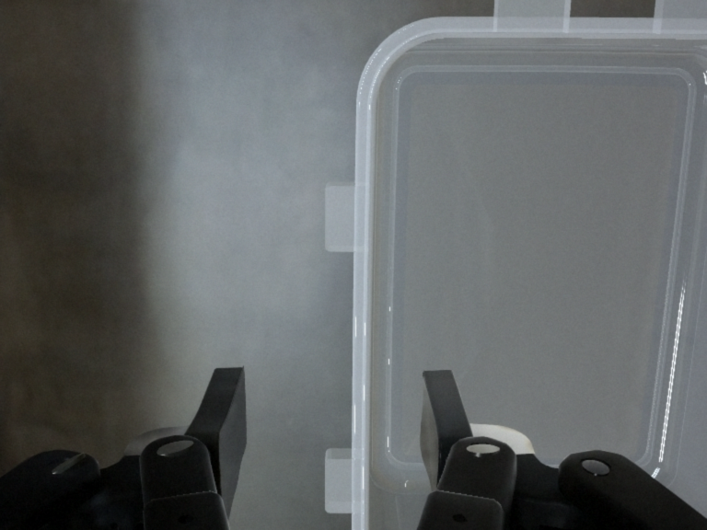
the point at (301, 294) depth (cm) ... 30
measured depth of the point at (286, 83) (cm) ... 28
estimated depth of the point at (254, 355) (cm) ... 30
